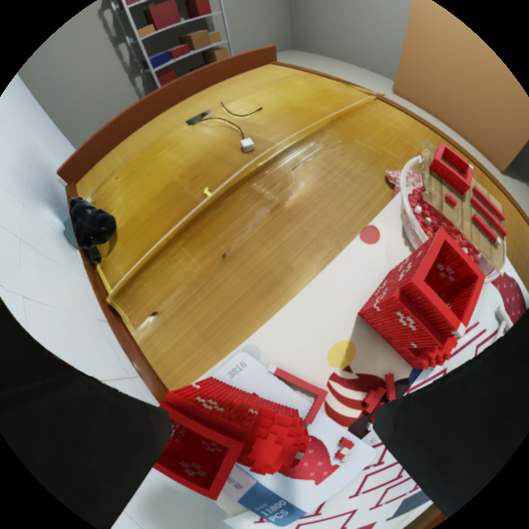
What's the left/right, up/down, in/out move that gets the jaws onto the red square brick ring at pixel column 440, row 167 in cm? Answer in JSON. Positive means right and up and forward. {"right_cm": 20.1, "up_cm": 17.2, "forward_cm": 10.2}
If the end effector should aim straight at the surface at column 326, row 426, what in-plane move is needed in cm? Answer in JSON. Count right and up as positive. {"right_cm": 5.4, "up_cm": -9.3}
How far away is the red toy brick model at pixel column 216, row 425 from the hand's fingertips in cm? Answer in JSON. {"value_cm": 6.2}
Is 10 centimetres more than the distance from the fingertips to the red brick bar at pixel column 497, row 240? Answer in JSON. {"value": false}
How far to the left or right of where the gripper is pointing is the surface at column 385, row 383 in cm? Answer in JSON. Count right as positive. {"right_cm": 11.7}
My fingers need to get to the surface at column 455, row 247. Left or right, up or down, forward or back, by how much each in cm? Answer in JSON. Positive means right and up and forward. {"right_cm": 13.2, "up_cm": 6.8, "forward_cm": 4.4}
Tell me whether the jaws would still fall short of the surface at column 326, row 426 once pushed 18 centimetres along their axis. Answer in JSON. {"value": false}
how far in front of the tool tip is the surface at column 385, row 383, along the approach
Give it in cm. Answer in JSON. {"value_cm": 10.8}
